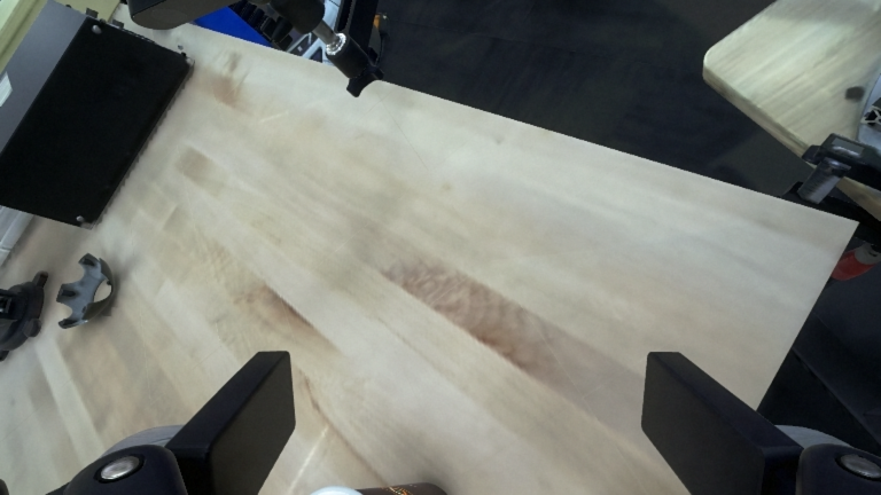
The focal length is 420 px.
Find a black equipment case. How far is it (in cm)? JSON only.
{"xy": [77, 67], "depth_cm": 62.1}
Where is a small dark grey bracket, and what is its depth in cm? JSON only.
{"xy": [84, 298], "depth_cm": 64.8}
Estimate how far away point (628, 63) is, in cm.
132.0
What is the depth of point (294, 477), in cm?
38.9
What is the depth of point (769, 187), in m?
1.04
